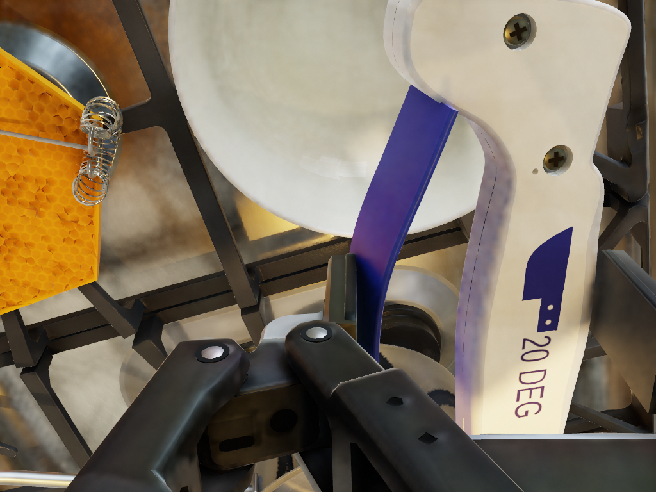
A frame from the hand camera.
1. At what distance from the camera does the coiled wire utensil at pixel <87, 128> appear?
314 millimeters.
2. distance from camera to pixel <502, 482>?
79 millimeters.
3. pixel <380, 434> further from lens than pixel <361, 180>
No.
